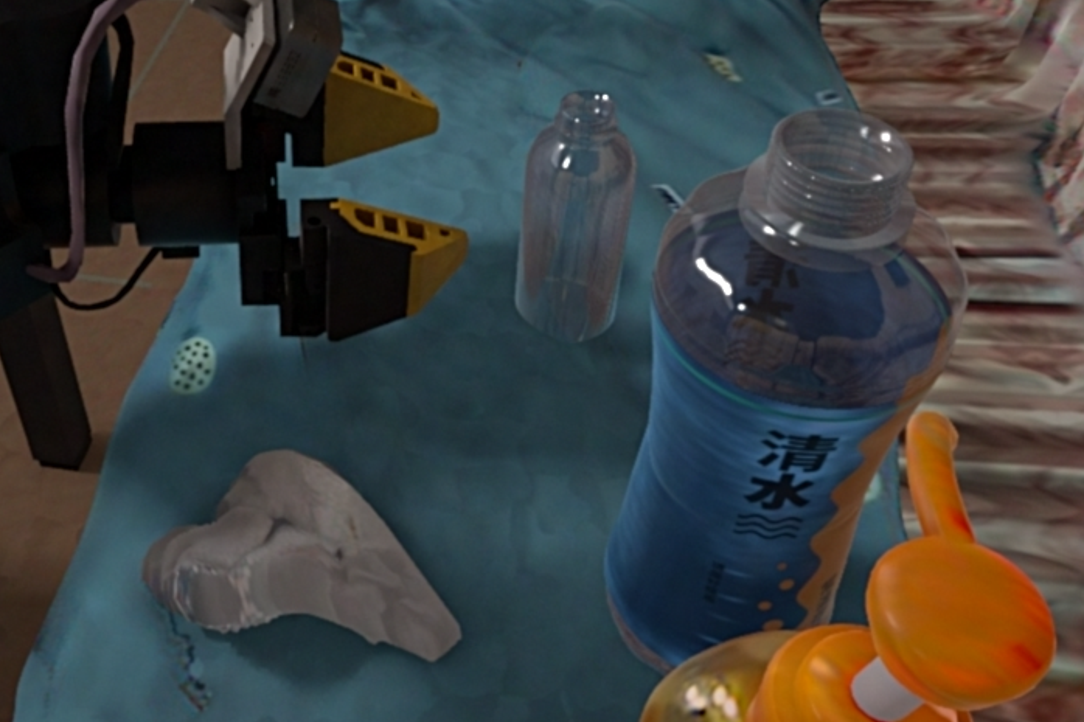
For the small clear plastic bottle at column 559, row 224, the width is 5 cm.
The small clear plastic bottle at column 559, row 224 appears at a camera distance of 55 cm.
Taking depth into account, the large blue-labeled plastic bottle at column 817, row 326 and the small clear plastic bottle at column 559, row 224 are 23 cm apart.
